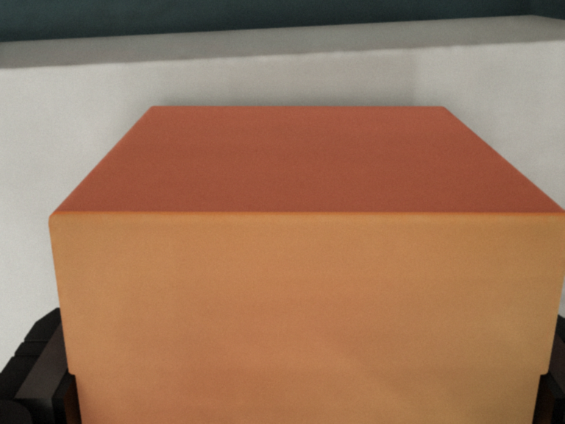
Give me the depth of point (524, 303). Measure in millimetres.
Approximately 86 mm.
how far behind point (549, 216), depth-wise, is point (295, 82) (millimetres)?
About 74 mm.
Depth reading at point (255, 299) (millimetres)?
Maybe 86 mm.
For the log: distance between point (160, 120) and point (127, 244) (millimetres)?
Roughly 54 mm.
